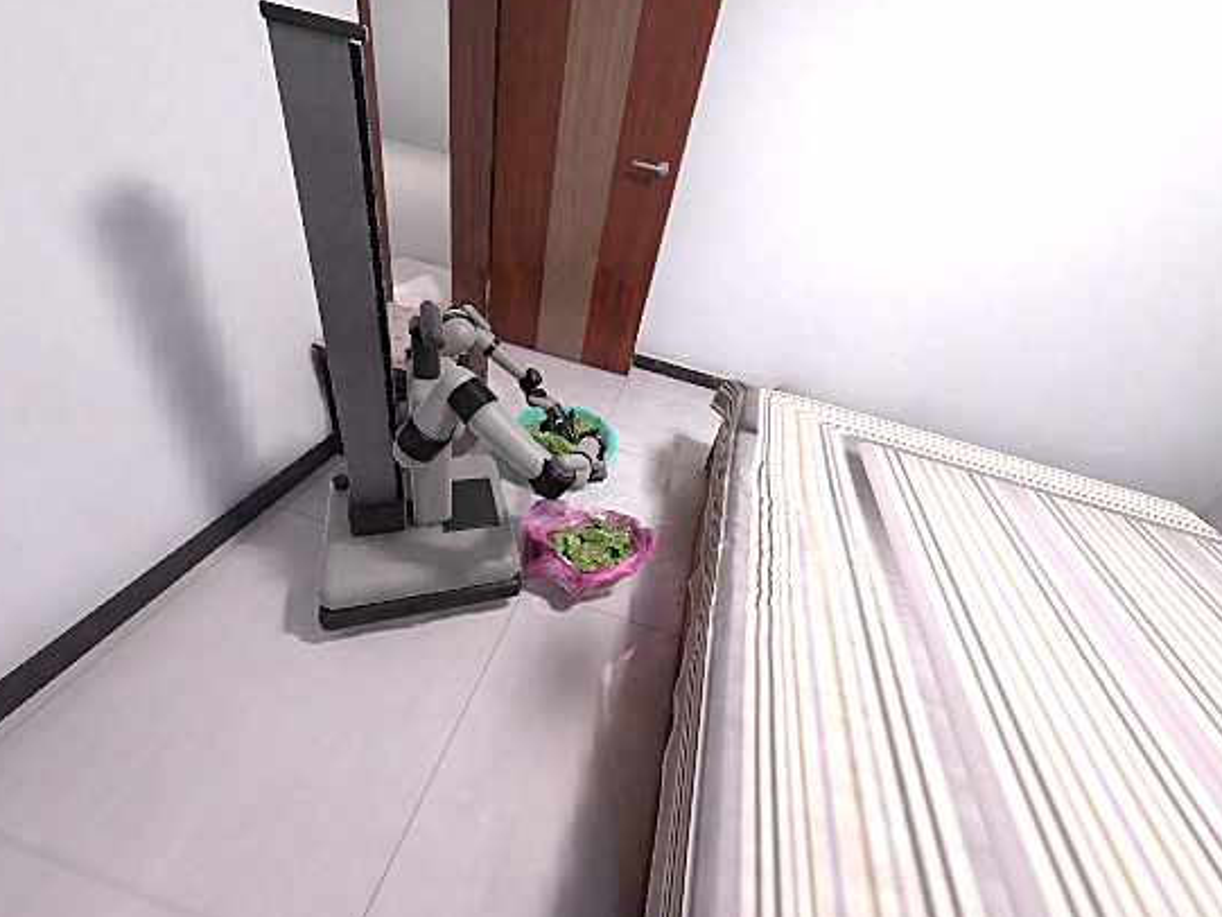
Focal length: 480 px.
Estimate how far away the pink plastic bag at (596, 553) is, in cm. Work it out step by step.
Physical span ≈ 36.1 cm
Endpoints: (522, 535), (641, 564)
Apparent span = sqrt((641 - 522)^2 + (564 - 535)^2) = 122 px
Depth = focal length * physical span / apparent span = 480 * 36.1 / 122 = 142.0 cm
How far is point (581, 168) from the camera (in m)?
2.100
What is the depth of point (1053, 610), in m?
1.097
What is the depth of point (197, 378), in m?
1.146
